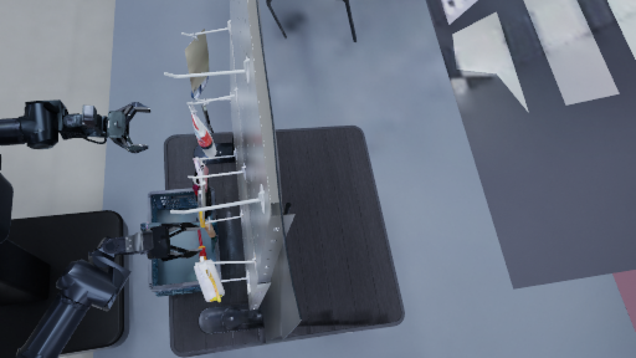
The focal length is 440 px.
The camera's distance to the paint roller located at (211, 293) comes out to 0.90 meters.
The camera is separated from the surface at (499, 221) by 2.53 meters.
The distance from the camera to the surface at (265, 138) is 0.45 meters.
The z-distance from the camera to the surface at (286, 168) is 1.62 meters.
The distance from the surface at (265, 138) to the paint roller located at (211, 293) is 0.55 meters.
